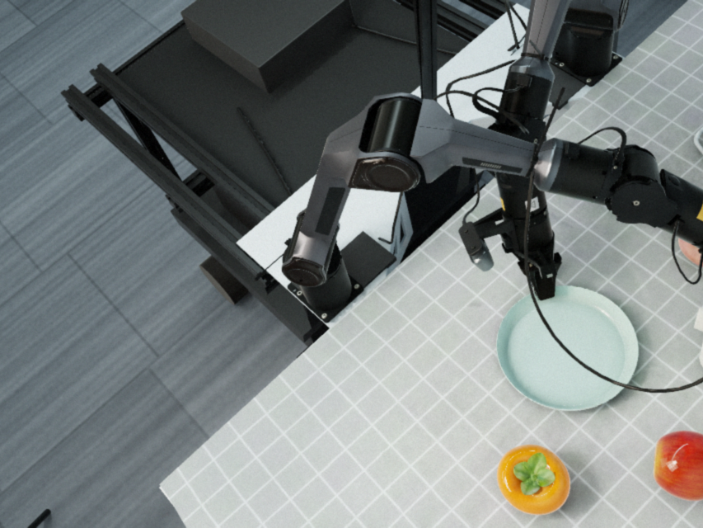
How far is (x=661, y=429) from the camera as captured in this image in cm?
100.0

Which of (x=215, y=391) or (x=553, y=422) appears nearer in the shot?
(x=553, y=422)

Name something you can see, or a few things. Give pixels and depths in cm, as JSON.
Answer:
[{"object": "red apple", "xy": [677, 459], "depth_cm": 90.5}, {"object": "orange persimmon", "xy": [541, 486], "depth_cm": 93.8}]

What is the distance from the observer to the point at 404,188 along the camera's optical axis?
2.785 ft

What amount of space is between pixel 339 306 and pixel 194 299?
41.90 inches

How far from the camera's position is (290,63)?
4.903ft

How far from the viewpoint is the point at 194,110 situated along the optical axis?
1519 mm

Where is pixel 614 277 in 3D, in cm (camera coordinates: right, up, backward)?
(37.3, -1.9, -112.4)

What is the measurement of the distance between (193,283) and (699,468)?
5.090ft

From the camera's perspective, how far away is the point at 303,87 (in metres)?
1.496

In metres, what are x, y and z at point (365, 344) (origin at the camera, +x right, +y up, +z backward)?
(0.020, -0.116, -1.144)

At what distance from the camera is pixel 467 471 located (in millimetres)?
1019

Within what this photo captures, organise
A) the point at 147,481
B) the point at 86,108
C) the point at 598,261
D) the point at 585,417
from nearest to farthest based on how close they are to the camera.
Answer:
the point at 585,417 < the point at 598,261 < the point at 86,108 < the point at 147,481

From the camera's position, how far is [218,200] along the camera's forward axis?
2.002 metres

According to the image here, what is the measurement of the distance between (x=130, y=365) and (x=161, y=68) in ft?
2.780

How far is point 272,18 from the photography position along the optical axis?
1511 millimetres

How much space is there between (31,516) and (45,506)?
0.039 m

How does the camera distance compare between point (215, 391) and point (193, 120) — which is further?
point (215, 391)
